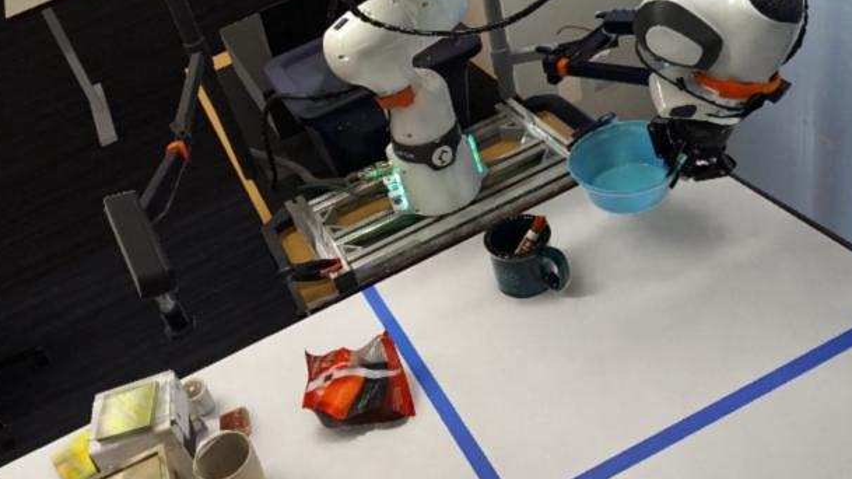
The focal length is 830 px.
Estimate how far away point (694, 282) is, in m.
1.233
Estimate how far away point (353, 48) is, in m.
1.239
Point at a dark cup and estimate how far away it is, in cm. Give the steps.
Location: (535, 266)
Opposite edges: (514, 214), (539, 295)
Size in the image = √((539 - 514)² + (295 - 214)²) = 85 px
Real size ≈ 13.2 cm
Depth = focal length · real size / size in the image = 830 · 13.2 / 85 = 128.9 cm
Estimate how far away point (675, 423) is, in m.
1.058
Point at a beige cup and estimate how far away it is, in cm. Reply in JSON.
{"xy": [214, 464], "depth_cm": 113.6}
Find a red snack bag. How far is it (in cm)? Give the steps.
Location: (360, 374)
Opposite edges: (303, 396), (404, 372)
Size in the image = √((404 - 303)² + (396 - 372)²) = 104 px
Real size ≈ 14.9 cm
Depth = focal length · real size / size in the image = 830 · 14.9 / 104 = 118.9 cm
